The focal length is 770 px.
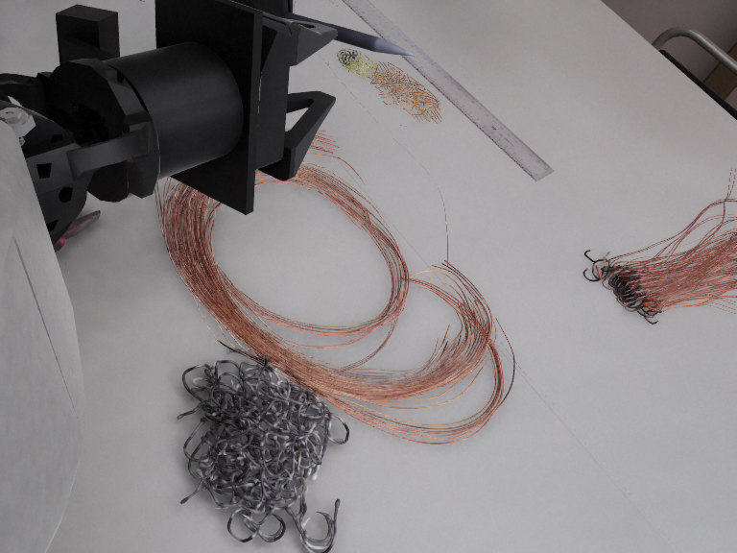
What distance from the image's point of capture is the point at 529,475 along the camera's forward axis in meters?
0.515

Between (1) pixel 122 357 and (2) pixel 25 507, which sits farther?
(1) pixel 122 357

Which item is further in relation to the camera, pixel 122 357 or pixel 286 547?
pixel 122 357

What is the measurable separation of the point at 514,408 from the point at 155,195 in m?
0.293

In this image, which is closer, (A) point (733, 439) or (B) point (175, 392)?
(B) point (175, 392)

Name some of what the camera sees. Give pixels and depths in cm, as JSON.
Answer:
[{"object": "clear plastic ruler", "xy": [440, 79], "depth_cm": 78.8}]

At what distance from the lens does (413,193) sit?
25.91 inches

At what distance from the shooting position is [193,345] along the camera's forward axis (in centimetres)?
48.2

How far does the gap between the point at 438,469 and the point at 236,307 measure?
0.168 m

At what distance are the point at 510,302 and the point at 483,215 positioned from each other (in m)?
0.095

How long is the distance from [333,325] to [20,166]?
317 millimetres

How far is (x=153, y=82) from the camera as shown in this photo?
1.095ft

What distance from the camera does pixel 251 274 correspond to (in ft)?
1.757

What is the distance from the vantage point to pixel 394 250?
1.948 feet

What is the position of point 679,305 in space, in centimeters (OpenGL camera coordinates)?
(28.1, -2.6, -69.8)

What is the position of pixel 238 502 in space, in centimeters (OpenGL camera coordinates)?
(-6.9, -12.0, -41.2)

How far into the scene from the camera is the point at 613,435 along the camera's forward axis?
0.567 m

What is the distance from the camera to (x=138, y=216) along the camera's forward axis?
53.1 cm
